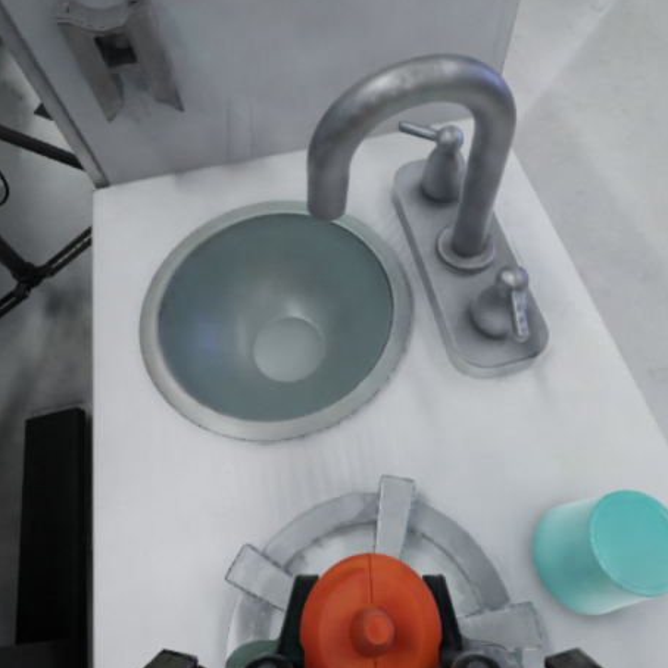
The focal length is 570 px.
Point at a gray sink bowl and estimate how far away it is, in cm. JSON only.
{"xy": [305, 300], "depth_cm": 41.6}
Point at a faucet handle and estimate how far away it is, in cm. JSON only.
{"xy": [436, 189], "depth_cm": 36.2}
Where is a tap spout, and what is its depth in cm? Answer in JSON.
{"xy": [380, 90], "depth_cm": 21.8}
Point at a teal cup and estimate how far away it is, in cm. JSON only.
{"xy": [615, 542], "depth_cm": 22.0}
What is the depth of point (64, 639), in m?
0.61
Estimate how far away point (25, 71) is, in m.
0.32
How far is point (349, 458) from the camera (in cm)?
30.3
